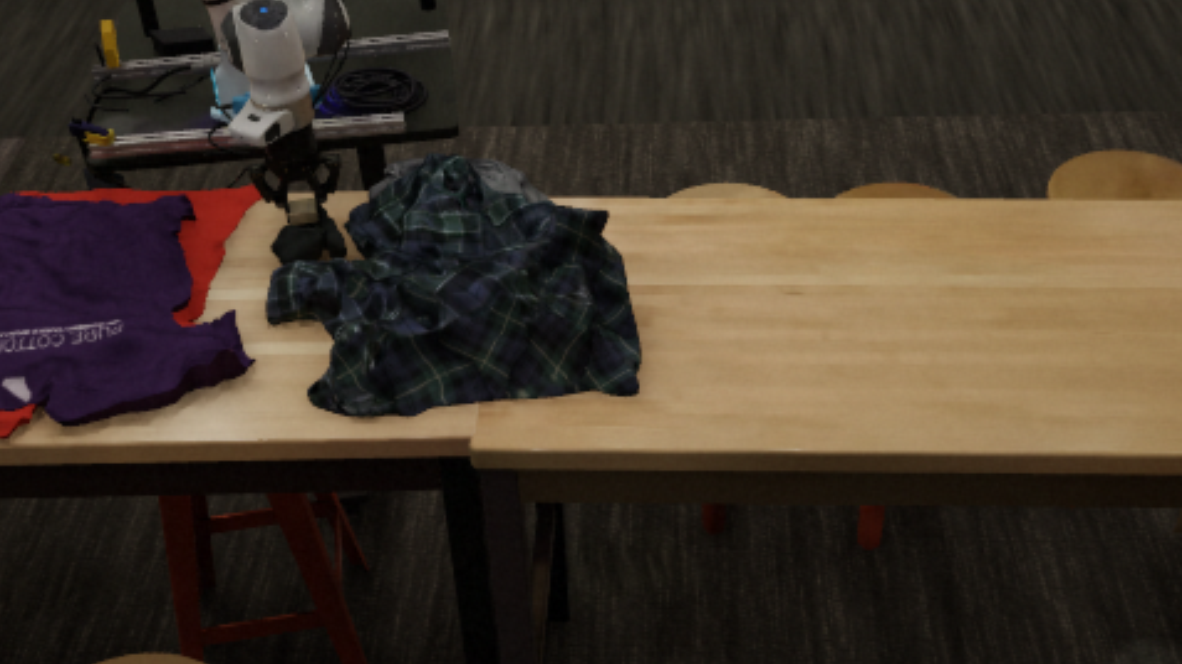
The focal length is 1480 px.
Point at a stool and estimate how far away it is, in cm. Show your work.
Position in the image: (323, 588)
Opposite edges: (173, 599), (344, 595)
Size in pixels = √((344 - 173)² + (599 - 595)²) = 171 px
True size ≈ 30.0 cm
Depth = focal length · true size / size in pixels = 1480 · 30.0 / 171 = 259.6 cm
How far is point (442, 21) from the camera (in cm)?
281.0
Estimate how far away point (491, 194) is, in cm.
219.7
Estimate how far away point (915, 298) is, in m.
2.201
